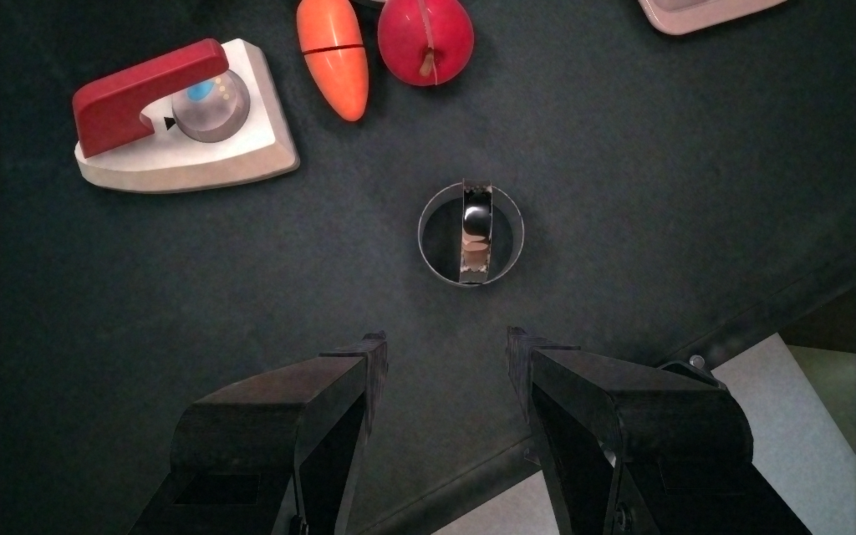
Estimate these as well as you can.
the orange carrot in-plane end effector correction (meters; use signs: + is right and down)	[-0.05, -0.10]
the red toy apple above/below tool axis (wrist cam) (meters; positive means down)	-0.10
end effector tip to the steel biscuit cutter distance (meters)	0.08
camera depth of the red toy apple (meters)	0.24
